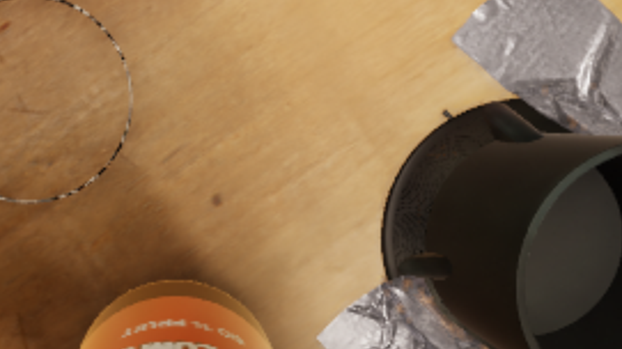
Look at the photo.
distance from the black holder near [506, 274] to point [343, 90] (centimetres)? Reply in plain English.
Somewhere around 8.8cm.
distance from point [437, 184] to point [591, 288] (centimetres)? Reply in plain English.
Somewhere around 7.2cm.
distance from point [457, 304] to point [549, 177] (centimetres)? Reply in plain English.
Somewhere around 5.9cm.
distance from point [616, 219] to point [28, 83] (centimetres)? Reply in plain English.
Somewhere around 22.6cm.
